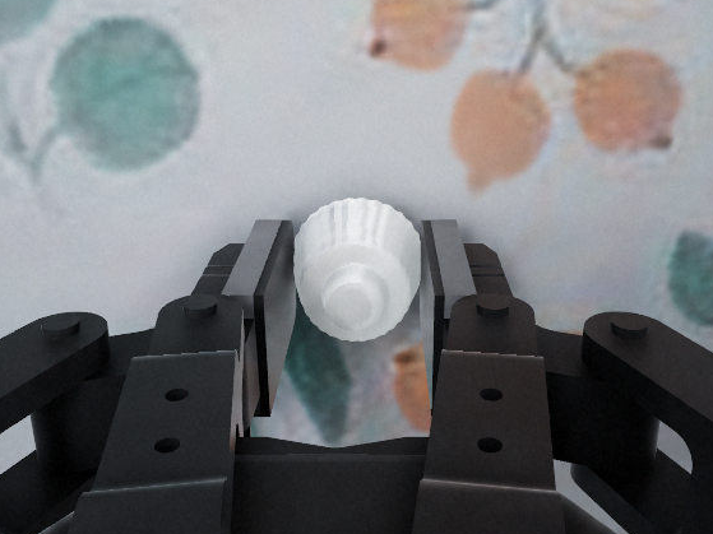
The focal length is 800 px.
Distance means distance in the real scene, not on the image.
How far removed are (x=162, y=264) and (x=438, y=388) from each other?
102 millimetres

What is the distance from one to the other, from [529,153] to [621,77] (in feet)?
0.077

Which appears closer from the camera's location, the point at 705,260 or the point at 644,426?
the point at 644,426

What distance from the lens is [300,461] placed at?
87 millimetres

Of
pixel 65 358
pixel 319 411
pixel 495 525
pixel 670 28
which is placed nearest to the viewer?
pixel 495 525

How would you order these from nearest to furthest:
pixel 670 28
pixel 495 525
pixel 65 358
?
pixel 495 525 < pixel 65 358 < pixel 670 28

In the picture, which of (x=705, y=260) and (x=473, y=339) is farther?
(x=705, y=260)

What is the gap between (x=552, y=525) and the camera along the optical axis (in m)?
0.065

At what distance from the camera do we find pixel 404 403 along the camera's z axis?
186 mm

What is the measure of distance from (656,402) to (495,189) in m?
0.076

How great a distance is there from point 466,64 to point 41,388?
99 mm

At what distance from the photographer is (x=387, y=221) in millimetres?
155

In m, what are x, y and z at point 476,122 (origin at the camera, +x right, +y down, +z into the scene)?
(0.024, -0.029, 0.161)

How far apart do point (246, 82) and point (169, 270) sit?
4.5 centimetres

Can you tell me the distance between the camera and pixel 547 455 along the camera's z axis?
7.8 cm

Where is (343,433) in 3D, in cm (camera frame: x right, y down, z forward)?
(-0.3, 3.9, 19.0)

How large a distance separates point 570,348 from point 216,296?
53 millimetres

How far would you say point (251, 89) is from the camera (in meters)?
0.160

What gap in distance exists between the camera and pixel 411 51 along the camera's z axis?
0.156 meters

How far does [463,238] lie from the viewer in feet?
0.561

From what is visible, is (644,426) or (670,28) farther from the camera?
(670,28)

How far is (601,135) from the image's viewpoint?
6.38 inches

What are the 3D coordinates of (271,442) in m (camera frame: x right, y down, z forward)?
(-0.010, 0.020, 0.092)
